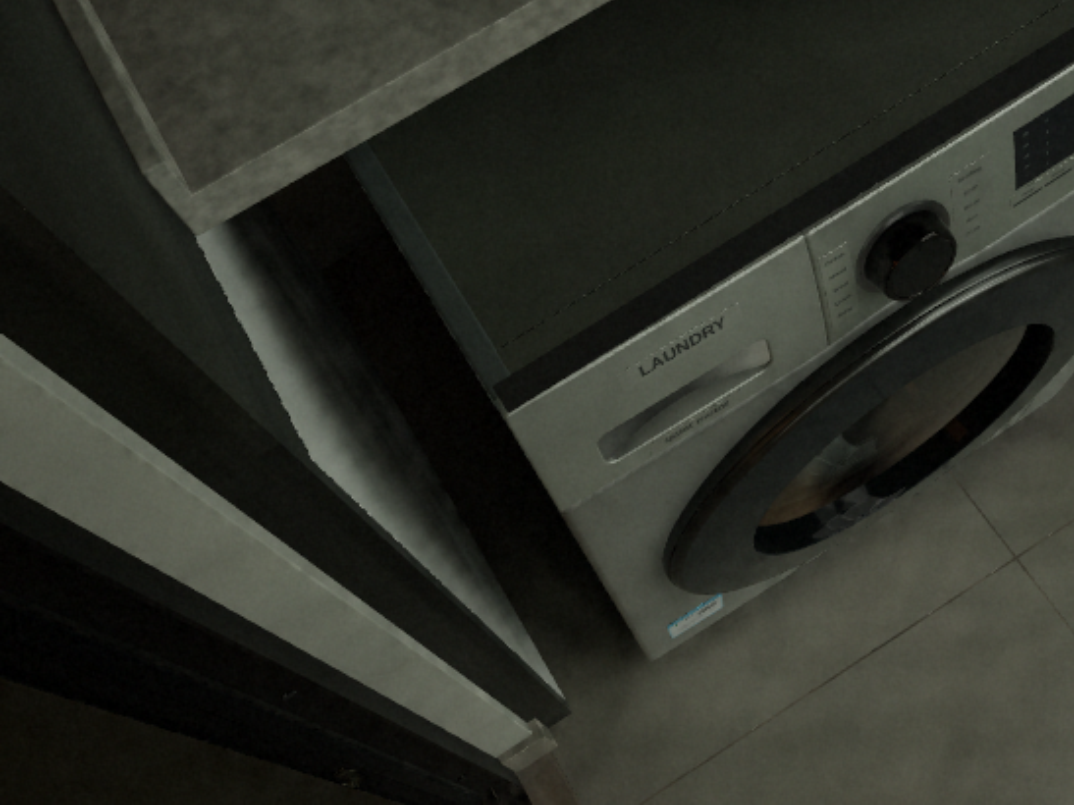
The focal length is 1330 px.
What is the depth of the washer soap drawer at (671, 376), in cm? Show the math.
Actual size: about 23.0 cm
Opposite edges: (526, 457), (818, 295)
Size in the image = sqrt((818 - 526)^2 + (457 - 295)^2) = 334 px
Depth = focal length * actual size / size in the image = 1330 * 23.0 / 334 = 91.6 cm
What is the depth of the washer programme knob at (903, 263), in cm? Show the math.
Actual size: about 6.3 cm
Opposite edges: (877, 290), (944, 224)
Size in the image = sqrt((944 - 877)^2 + (290 - 224)^2) = 94 px
Depth = focal length * actual size / size in the image = 1330 * 6.3 / 94 = 89.1 cm
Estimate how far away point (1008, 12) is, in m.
0.933
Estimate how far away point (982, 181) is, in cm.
93.2
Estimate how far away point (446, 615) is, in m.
1.082
